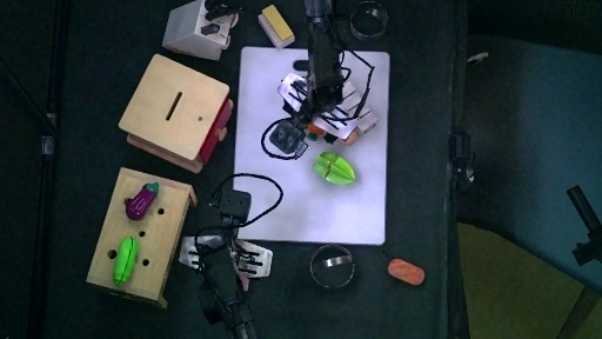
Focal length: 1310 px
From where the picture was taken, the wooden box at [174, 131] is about 7.5ft away.
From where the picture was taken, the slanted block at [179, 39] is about 7.7ft away.
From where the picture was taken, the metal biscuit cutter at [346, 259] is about 7.4ft away.
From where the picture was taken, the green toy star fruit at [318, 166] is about 7.7ft away.
